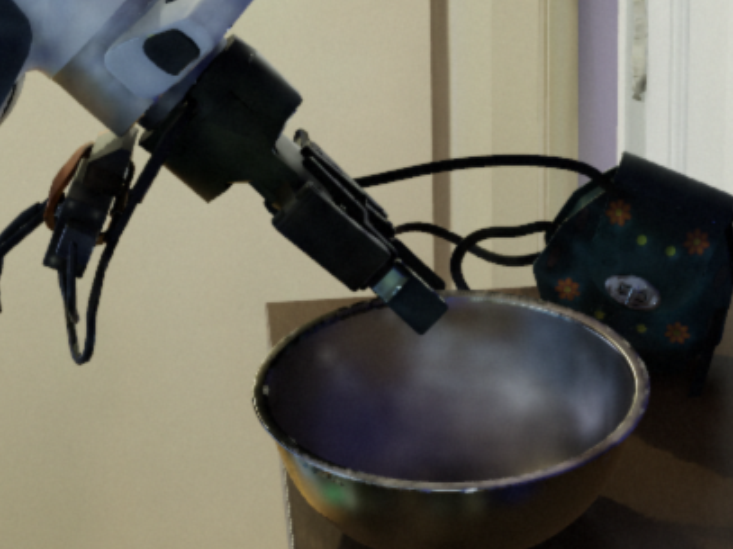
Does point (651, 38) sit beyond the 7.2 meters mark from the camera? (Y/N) N
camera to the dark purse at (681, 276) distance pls about 1.75 meters
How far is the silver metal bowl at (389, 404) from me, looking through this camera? about 1.71 meters
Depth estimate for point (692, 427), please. about 1.73 meters
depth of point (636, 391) about 1.62 meters
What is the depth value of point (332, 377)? about 1.70 meters
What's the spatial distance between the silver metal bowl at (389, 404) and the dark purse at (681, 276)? about 0.17 meters
